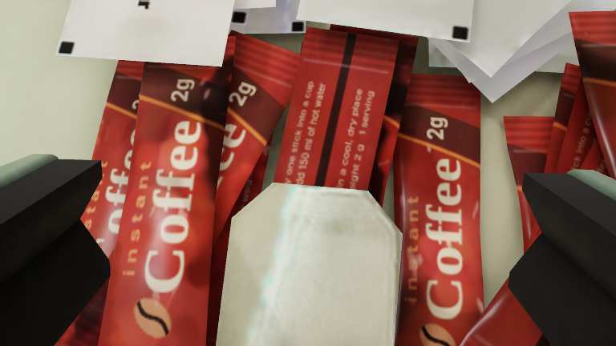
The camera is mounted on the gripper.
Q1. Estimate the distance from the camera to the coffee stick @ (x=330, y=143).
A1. about 0.131 m

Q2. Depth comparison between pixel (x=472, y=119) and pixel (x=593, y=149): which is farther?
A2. pixel (x=472, y=119)

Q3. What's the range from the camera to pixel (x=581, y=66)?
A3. about 0.129 m

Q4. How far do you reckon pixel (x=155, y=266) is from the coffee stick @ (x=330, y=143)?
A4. about 0.051 m

